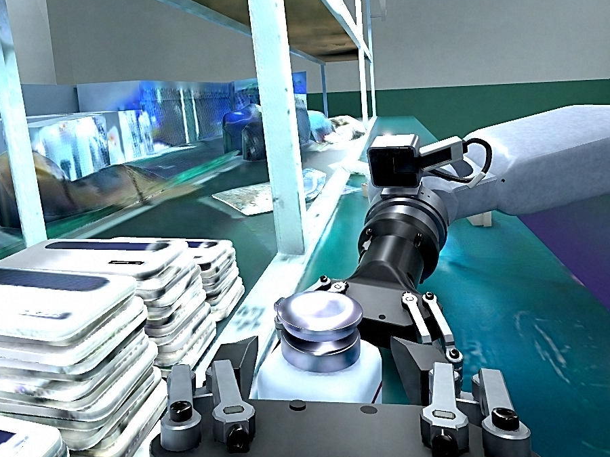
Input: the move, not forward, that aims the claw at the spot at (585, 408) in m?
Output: 0.184 meters to the right, then 0.077 meters down
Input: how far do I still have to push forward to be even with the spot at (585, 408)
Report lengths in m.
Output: 0.111 meters
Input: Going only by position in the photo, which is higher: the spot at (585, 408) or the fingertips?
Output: The fingertips
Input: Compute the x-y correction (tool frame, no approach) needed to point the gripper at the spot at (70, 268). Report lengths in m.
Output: 0.204 meters to the left, then 0.010 meters up
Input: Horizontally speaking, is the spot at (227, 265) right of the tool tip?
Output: No
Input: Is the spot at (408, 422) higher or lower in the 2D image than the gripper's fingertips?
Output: Lower
